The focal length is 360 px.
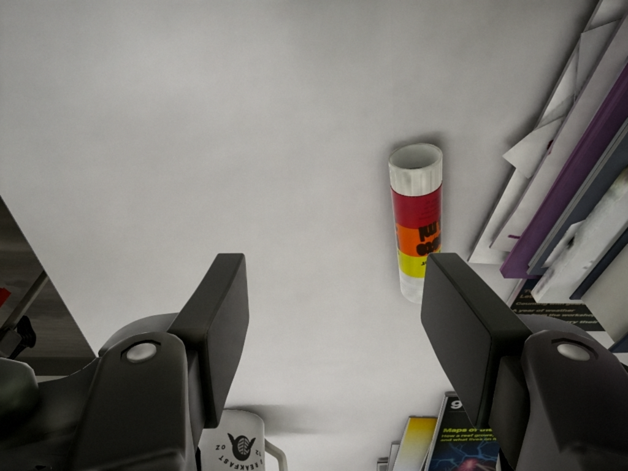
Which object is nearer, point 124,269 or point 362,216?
point 362,216

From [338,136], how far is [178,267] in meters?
0.155

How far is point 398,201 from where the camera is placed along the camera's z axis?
208mm

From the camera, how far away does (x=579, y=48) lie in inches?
6.48

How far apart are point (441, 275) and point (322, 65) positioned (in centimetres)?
13.8

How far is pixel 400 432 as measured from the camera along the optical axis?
1.599 feet

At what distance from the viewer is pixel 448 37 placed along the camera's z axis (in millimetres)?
174

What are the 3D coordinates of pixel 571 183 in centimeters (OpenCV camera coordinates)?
(14.1, -2.9, 19.7)

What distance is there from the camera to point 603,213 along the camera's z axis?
0.197 meters

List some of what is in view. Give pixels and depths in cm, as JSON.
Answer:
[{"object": "pale grey magazine", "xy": [529, 202], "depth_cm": 21.4}, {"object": "thin book", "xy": [585, 248], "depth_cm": 21.1}, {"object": "purple magazine", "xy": [554, 208], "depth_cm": 20.9}, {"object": "glue stick", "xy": [411, 225], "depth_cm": 21.4}, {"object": "dark grey magazine", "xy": [587, 194], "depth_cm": 19.6}]

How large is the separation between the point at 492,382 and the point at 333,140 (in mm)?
166

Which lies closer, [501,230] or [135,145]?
[135,145]

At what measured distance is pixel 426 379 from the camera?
395 millimetres

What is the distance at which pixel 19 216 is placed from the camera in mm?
234

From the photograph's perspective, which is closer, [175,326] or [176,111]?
[175,326]

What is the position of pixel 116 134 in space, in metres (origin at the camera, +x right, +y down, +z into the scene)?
(-0.110, -0.056, 0.200)

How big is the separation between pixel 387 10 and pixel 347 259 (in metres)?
0.161

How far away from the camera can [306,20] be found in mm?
167
